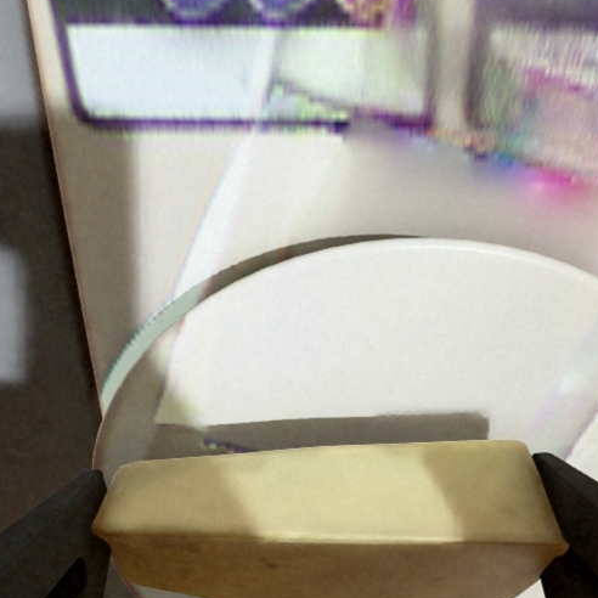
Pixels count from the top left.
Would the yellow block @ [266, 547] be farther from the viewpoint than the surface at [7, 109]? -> nope
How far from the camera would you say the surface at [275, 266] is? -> 0.11 metres
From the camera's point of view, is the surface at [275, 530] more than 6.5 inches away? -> nope
